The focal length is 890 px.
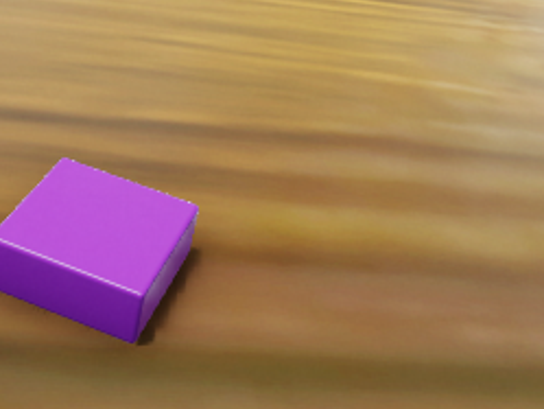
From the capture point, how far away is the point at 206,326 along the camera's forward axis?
0.492ft

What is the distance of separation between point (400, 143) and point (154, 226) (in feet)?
0.273

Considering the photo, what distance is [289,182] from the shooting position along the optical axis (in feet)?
0.624

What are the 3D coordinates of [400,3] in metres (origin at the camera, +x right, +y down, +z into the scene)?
(0.040, -0.063, 0.284)

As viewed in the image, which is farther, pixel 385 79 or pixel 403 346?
pixel 385 79

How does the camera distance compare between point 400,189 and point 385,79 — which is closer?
point 400,189

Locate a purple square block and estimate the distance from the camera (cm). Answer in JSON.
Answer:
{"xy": [44, 254], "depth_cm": 13.8}

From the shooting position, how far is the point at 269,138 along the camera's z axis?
203 millimetres

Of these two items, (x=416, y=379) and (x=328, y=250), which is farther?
(x=328, y=250)

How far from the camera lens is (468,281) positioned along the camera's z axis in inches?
6.97

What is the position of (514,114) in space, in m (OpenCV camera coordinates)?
(0.062, -0.023, 0.239)

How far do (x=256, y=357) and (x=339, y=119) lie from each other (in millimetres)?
85

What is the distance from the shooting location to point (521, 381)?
15.8 centimetres

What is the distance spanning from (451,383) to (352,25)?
0.450ft

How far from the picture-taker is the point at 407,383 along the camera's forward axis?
151 mm

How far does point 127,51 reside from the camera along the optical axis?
22.1 centimetres

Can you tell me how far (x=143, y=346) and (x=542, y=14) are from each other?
0.689 feet

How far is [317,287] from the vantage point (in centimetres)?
16.5
